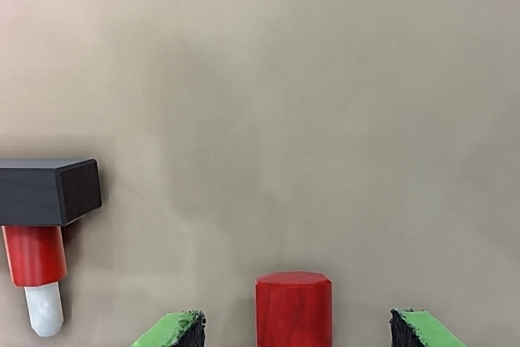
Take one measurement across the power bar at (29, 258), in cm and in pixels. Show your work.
Actual size ≈ 4.9 cm
Edges: (29, 158), (29, 316)
Size in the image = 316 - 158 = 158 px
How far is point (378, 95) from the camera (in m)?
0.14
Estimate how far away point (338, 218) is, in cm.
14.0
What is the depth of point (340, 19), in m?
0.14
